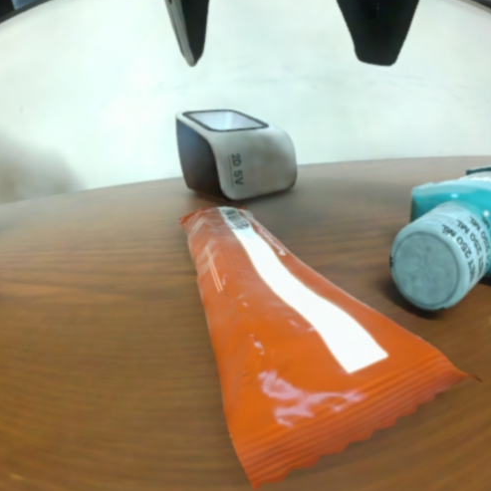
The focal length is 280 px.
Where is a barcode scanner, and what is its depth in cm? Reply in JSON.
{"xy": [266, 164], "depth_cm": 25.8}
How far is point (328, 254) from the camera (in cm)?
13.6
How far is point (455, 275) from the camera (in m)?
0.07
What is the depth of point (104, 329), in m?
0.09
